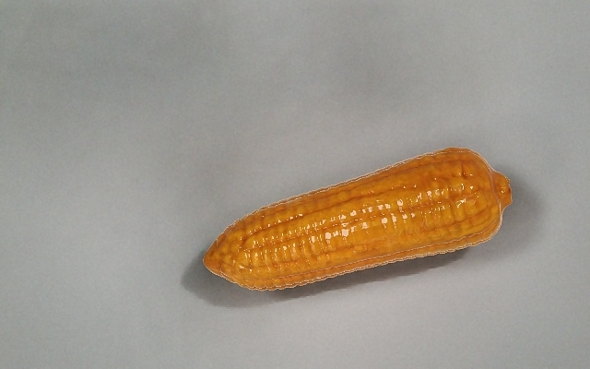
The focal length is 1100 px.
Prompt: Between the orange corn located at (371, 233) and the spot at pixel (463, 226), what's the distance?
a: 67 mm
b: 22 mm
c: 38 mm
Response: c

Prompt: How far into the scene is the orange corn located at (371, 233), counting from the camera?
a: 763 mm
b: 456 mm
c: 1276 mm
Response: b

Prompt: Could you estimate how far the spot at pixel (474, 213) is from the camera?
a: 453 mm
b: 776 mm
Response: a

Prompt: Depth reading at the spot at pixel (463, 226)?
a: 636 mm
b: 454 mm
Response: b

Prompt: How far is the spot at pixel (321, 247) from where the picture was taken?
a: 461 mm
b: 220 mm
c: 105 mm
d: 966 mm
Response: a

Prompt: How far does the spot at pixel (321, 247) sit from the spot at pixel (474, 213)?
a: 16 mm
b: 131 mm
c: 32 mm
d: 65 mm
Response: d

